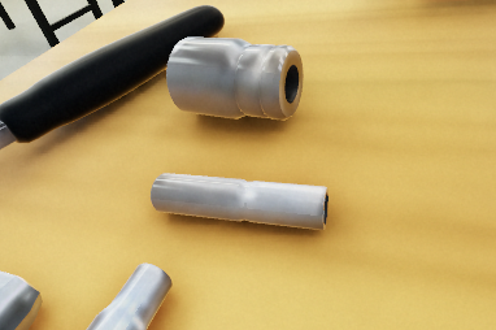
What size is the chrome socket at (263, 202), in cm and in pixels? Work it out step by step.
Real span ≈ 5.1 cm
Edge pixels: (150, 193), (328, 208)
Span in the image = √((328 − 150)² + (208 − 193)²) = 179 px
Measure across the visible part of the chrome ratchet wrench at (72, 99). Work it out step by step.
Real span ≈ 2.4 cm
Edge pixels: (58, 69), (82, 118)
Span in the image = √((82 − 58)² + (118 − 69)²) = 55 px
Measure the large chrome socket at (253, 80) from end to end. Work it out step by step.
Real span ≈ 5.2 cm
Edge pixels: (166, 70), (302, 87)
Span in the image = √((302 − 166)² + (87 − 70)²) = 137 px
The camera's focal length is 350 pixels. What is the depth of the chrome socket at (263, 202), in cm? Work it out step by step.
Depth = focal length × real span / span in the image = 350 × 5.1 / 179 = 10.0 cm
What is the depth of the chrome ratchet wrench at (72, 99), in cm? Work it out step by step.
Depth = focal length × real span / span in the image = 350 × 2.4 / 55 = 15.3 cm
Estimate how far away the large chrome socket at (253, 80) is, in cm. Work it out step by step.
Depth = focal length × real span / span in the image = 350 × 5.2 / 137 = 13.3 cm
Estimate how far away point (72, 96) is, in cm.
14.6
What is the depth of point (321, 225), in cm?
8.9
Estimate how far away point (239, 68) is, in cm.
12.1
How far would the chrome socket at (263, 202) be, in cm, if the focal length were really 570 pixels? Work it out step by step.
Depth = focal length × real span / span in the image = 570 × 5.1 / 179 = 16.2 cm
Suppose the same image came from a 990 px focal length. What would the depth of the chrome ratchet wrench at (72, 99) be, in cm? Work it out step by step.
Depth = focal length × real span / span in the image = 990 × 2.4 / 55 = 43.2 cm
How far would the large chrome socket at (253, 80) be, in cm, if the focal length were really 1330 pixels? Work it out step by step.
Depth = focal length × real span / span in the image = 1330 × 5.2 / 137 = 50.5 cm
